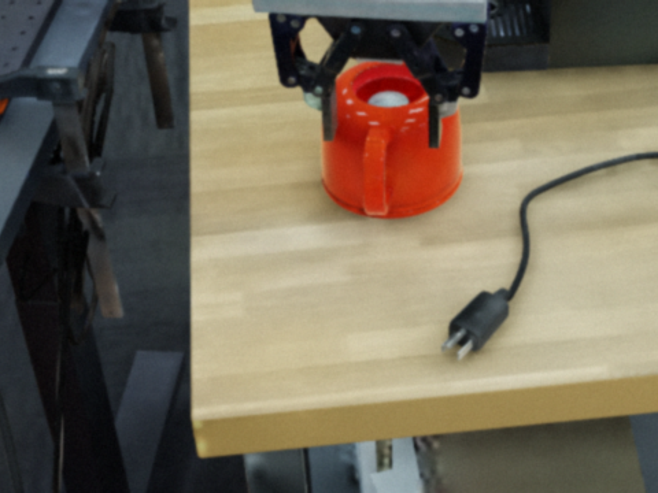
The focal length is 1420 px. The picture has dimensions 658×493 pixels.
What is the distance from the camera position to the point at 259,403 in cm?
91.2

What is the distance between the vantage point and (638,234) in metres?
1.016

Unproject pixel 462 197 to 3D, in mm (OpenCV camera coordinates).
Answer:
(100, -36, 1060)

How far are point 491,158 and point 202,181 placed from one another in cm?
22.4

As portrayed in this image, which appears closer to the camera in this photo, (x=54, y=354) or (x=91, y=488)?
(x=54, y=354)

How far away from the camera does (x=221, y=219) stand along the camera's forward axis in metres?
1.056

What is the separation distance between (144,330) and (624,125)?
1077mm

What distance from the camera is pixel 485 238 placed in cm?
102.2

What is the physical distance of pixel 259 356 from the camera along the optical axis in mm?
944

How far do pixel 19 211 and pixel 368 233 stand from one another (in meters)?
0.266

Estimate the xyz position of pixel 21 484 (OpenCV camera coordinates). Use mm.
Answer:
(-254, 196, 1176)

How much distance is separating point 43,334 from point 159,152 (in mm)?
975

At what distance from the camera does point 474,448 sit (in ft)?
4.481

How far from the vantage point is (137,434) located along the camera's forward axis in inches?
70.78

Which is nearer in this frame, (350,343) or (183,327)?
(350,343)

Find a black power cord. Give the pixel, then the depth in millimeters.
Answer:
[472, 334], 924 millimeters

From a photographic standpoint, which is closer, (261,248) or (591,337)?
(591,337)

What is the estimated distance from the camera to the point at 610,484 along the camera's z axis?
132.3cm
